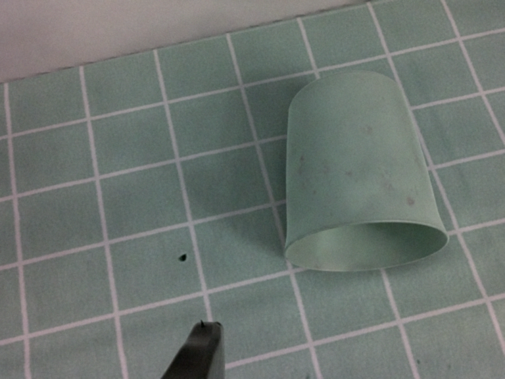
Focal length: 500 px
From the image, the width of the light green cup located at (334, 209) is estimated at 6 cm.
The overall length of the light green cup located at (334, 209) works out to 10 cm.
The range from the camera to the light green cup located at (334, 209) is 21 cm.
